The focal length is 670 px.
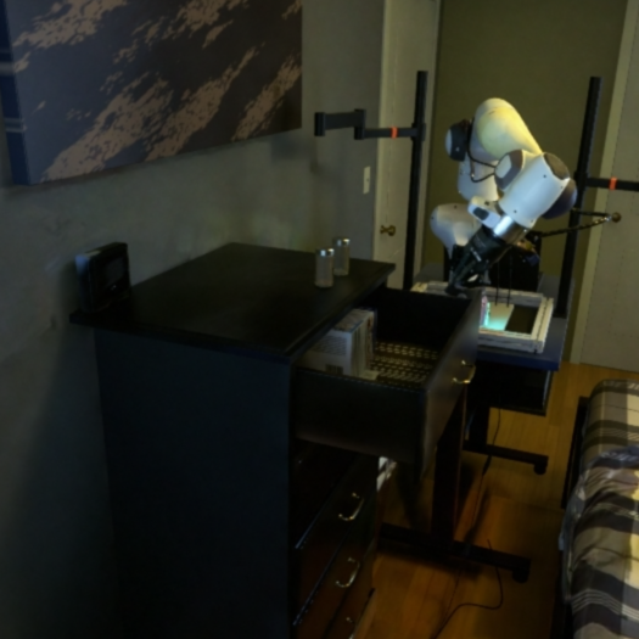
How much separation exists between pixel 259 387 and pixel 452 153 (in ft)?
2.830

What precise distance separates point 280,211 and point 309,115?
373 millimetres

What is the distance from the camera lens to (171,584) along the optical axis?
1562 millimetres

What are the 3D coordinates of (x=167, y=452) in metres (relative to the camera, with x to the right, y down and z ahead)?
(-0.321, 0.280, 1.431)

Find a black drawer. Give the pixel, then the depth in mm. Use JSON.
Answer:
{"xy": [326, 410], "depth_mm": 1281}

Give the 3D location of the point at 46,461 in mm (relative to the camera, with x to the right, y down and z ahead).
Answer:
(-559, 292, 1397)

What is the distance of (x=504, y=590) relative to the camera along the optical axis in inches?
90.34

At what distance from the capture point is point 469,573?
2.370 metres

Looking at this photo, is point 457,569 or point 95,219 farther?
point 457,569

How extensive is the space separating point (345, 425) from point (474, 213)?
500mm

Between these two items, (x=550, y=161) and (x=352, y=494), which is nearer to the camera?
(x=550, y=161)

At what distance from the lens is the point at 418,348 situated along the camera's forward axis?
1730 millimetres

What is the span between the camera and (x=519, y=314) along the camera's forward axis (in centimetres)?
231.6

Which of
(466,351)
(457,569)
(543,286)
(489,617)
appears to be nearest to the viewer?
(466,351)

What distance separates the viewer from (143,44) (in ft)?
4.569

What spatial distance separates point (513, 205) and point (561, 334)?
969 mm

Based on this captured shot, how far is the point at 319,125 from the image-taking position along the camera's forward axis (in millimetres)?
1973

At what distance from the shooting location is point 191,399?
135.8cm
